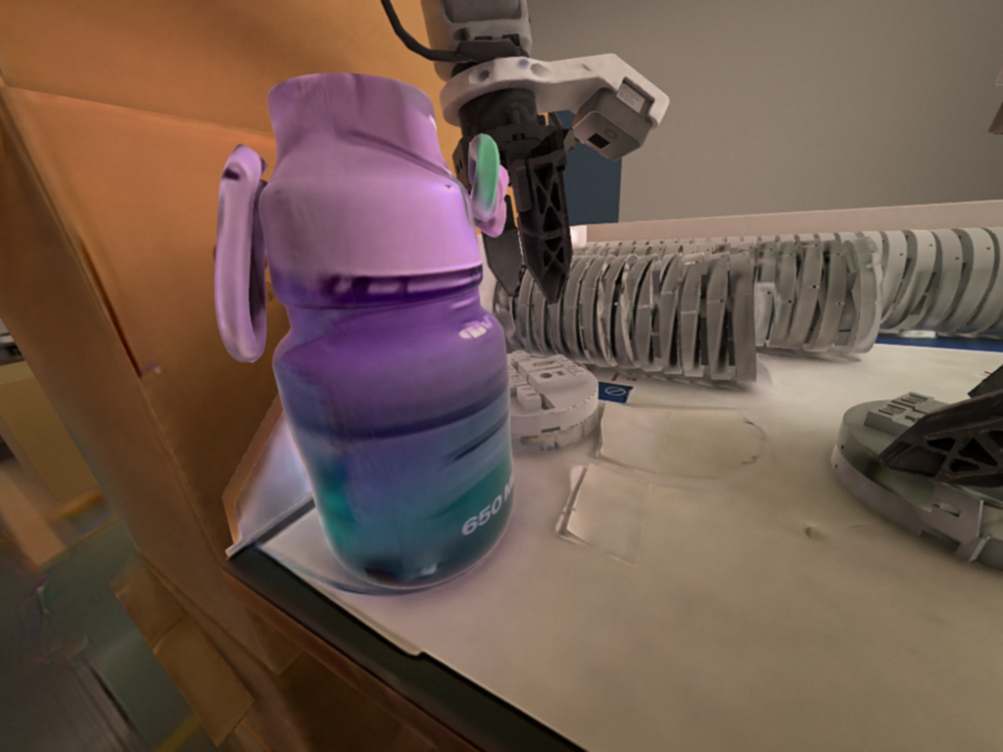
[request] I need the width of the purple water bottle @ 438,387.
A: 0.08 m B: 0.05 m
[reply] A
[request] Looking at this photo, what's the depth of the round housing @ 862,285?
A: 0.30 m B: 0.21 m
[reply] A
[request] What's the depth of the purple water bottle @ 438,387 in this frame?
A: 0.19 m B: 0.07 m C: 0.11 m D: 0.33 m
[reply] C
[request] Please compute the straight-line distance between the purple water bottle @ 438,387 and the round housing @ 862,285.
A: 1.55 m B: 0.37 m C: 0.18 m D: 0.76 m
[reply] B
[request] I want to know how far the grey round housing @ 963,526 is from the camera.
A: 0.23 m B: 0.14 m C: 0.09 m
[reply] B
